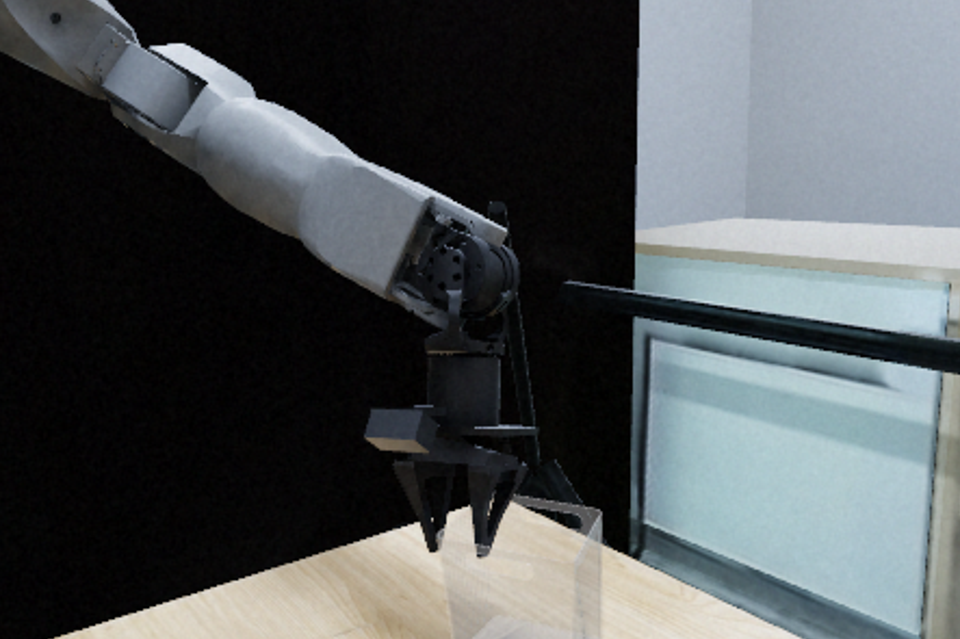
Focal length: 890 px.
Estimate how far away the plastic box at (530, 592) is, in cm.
68.7
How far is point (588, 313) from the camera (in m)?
1.99
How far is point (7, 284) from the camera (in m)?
1.70
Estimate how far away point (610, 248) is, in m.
1.90
